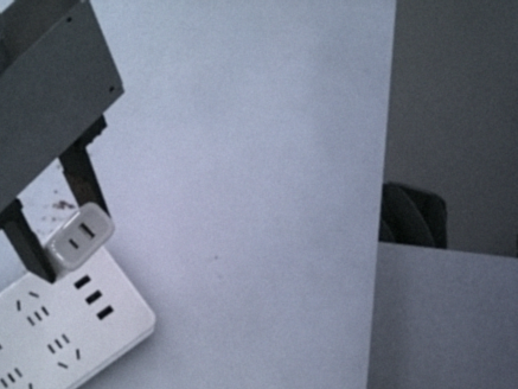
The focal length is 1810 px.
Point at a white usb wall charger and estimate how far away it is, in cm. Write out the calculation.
Pixel: (87, 223)
Endpoints: (51, 264), (104, 211)
Span in pixels = √((104 - 51)² + (264 - 211)²) = 75 px
True span ≈ 4.9 cm
Distance = focal length · true span / span in pixels = 1810 · 4.9 / 75 = 118.3 cm
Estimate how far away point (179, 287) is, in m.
1.357
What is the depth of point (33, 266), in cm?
120.3
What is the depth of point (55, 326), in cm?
131.5
